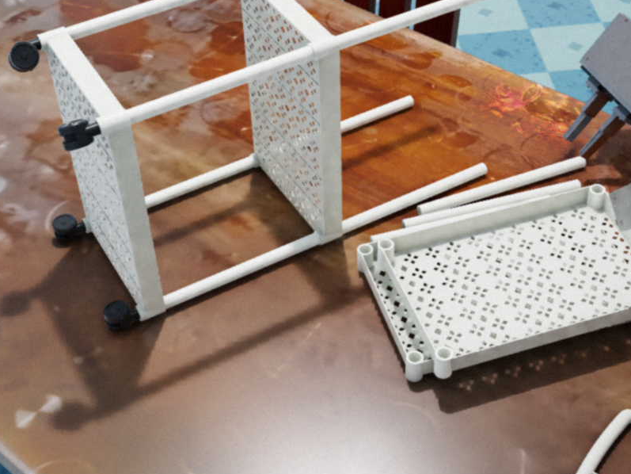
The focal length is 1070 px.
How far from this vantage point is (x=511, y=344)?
117.7cm

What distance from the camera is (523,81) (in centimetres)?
160.6

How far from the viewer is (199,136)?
154.1 centimetres

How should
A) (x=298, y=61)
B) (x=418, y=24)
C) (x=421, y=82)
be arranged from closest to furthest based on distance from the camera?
(x=298, y=61) < (x=421, y=82) < (x=418, y=24)

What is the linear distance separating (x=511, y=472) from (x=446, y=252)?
0.297 meters

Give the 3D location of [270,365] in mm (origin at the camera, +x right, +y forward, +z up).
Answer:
(-52, 1236, -148)

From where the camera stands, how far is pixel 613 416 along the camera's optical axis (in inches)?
45.99

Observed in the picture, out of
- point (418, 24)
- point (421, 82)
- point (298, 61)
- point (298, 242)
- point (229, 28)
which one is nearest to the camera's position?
point (298, 61)

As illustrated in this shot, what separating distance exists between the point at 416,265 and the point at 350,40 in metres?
0.288

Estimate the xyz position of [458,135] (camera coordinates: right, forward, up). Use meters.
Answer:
(0.203, 1.520, 0.143)

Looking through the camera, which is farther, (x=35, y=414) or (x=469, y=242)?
(x=469, y=242)

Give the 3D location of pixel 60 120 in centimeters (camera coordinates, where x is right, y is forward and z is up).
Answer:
(-37.6, 158.0, 17.1)

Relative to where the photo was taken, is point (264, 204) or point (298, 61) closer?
point (298, 61)

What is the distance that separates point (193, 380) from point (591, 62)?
0.670 m

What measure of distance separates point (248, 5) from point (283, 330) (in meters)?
0.403

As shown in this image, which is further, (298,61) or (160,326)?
(160,326)

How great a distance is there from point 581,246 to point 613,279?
0.292 feet

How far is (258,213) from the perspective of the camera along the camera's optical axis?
1.421 m

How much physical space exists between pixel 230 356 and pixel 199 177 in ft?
0.992

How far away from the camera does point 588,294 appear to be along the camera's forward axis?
125.1 centimetres

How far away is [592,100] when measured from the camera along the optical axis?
141.8 cm

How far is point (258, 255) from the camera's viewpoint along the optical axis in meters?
1.365

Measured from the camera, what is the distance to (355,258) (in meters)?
1.355
